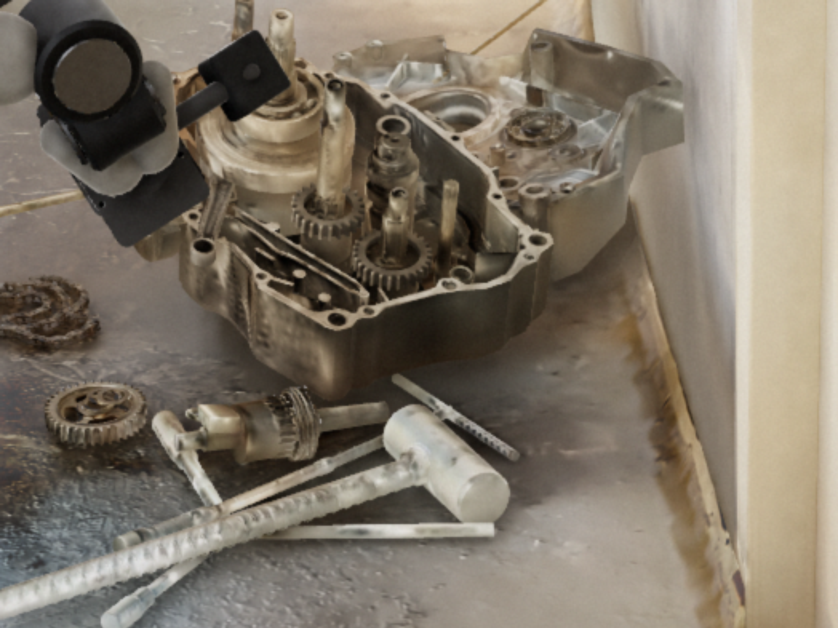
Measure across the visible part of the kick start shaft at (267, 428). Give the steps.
Physical span ~ 14.8 cm
Opposite edges: (174, 446), (388, 406)
Span in pixels = sqrt((388 - 174)**2 + (446 - 406)**2) = 218 px
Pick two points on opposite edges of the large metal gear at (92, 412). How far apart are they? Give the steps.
Physical span ~ 6.7 cm
Opposite edges: (44, 412), (146, 412)
Span in pixels = 146 - 44 = 102 px
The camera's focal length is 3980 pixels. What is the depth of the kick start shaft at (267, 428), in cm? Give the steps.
Depth = focal length * physical span / span in pixels = 3980 * 14.8 / 218 = 270.2 cm
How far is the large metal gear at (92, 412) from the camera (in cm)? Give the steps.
Depth = focal length * physical span / span in pixels = 3980 * 6.7 / 102 = 261.4 cm
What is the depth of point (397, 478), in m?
2.506
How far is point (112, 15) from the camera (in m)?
2.263
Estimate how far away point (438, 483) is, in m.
2.501
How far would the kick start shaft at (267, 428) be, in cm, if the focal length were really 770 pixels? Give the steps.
Depth = focal length * physical span / span in pixels = 770 * 14.8 / 218 = 52.3 cm
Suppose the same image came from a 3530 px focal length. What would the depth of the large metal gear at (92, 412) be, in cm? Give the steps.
Depth = focal length * physical span / span in pixels = 3530 * 6.7 / 102 = 231.9 cm
